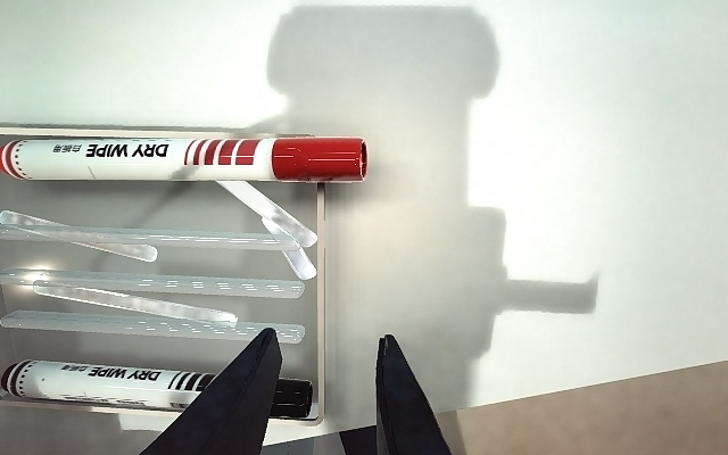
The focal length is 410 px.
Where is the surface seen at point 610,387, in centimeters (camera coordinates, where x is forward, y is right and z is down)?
(98.1, 58.2, 37.8)

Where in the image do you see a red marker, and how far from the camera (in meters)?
(321, 157), 0.135 meters

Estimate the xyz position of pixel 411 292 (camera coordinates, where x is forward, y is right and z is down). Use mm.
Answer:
(176, 20, 28)

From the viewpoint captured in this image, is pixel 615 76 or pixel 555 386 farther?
pixel 555 386

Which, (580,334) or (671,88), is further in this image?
(580,334)

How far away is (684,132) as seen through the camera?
0.154 m

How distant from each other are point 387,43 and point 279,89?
0.045 m

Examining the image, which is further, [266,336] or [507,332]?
[507,332]

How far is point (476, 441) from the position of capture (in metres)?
1.039

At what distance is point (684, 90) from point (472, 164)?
0.259ft

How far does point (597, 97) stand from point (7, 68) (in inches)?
9.08

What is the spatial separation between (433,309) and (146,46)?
0.156m

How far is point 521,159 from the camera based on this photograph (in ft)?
0.526

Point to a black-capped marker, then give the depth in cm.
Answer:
[40,383], 17.8 cm

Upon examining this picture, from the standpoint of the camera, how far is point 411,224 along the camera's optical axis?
16.9 centimetres

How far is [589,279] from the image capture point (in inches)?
6.65

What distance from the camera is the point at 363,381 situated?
0.187m

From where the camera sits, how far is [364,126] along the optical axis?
0.531 feet

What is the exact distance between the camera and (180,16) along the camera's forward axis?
0.517 ft
